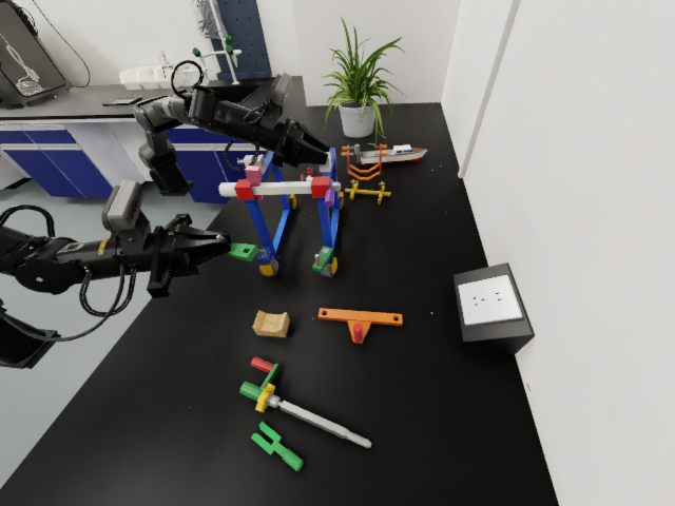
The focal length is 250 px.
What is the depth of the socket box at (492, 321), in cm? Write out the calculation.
True size ≈ 15.4 cm
Edges: (480, 268), (500, 353)
Apparent size = √((500 − 480)² + (353 − 268)²) = 87 px
Depth = focal length × true size / apparent size = 250 × 15.4 / 87 = 44.3 cm
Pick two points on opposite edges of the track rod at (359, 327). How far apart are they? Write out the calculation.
True size ≈ 6.3 cm
Edges: (358, 343), (361, 311)
Apparent size = √((361 − 358)² + (343 − 311)²) = 32 px
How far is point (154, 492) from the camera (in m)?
0.345
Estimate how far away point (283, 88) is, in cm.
42.6
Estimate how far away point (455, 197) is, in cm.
75.0
